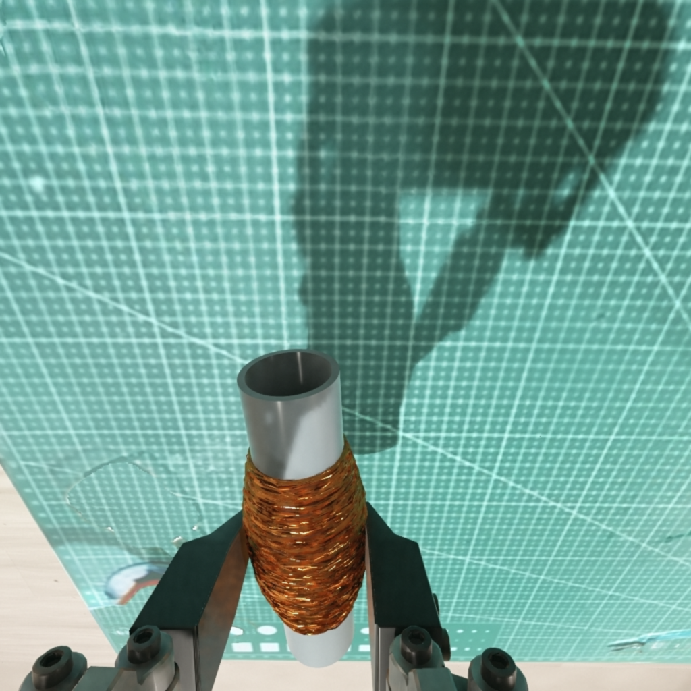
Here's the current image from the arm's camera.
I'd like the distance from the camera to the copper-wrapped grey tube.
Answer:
The camera is 91 millimetres from the copper-wrapped grey tube.
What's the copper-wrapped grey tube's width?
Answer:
Looks like 34 millimetres.
